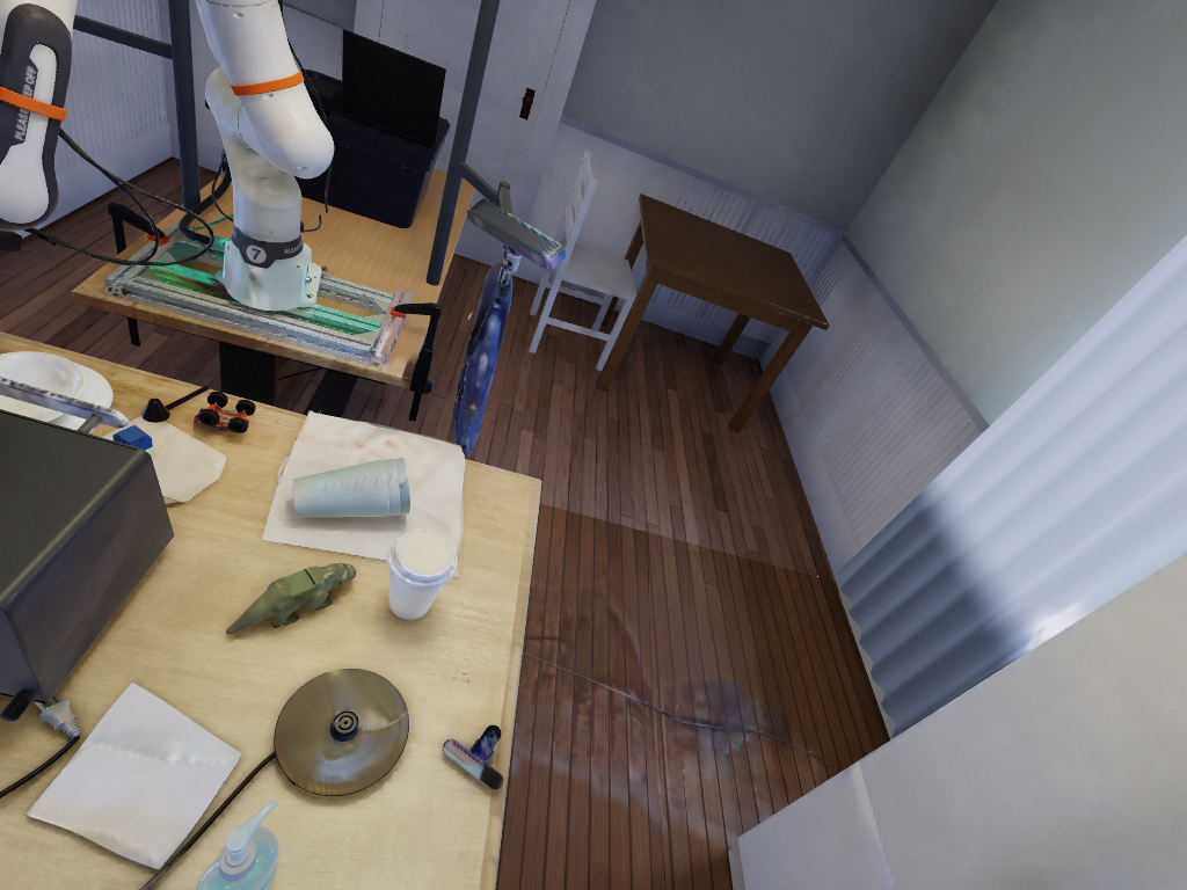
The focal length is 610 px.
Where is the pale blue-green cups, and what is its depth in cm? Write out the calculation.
Position in the image: (378, 497)
Edges: (348, 467), (353, 516)
Span in pixels = √((353 − 348)² + (516 − 467)²) = 49 px
Real span ≈ 7.4 cm
Depth = focal length × real span / span in pixels = 610 × 7.4 / 49 = 92.1 cm
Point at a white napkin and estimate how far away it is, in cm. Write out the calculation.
Position in the image: (157, 778)
Edges: (80, 748), (194, 825)
Span in pixels = √((194 − 80)² + (825 − 748)²) = 138 px
Real span ≈ 14.3 cm
Depth = focal length × real span / span in pixels = 610 × 14.3 / 138 = 63.2 cm
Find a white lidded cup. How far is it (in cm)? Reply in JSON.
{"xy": [407, 608], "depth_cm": 83.0}
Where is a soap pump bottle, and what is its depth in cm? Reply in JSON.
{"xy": [249, 858], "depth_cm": 51.3}
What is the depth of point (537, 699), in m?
1.801
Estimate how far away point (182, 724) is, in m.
0.671
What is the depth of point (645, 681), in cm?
197.0
